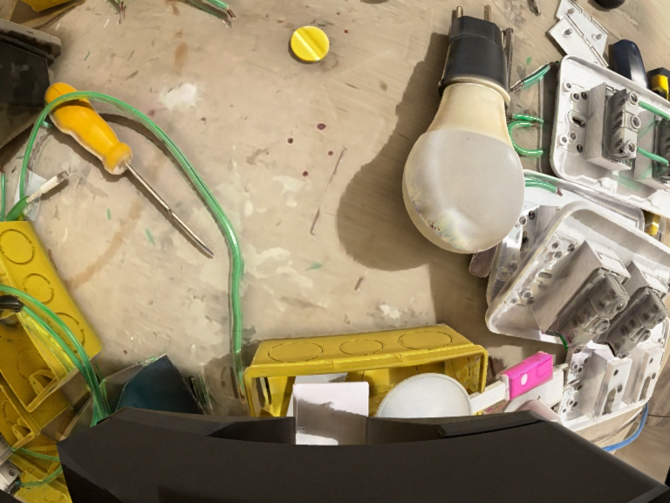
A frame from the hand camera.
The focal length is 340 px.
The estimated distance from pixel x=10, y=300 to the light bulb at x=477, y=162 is 8.9 inches.
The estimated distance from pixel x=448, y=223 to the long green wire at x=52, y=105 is 8.2 inches.
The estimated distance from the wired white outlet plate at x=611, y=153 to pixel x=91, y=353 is 12.4 inches.
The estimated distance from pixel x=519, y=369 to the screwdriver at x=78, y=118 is 10.2 inches.
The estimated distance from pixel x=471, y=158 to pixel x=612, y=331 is 5.0 inches.
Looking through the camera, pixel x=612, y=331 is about 5.4 inches away.
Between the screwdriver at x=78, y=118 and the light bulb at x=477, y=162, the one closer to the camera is the light bulb.
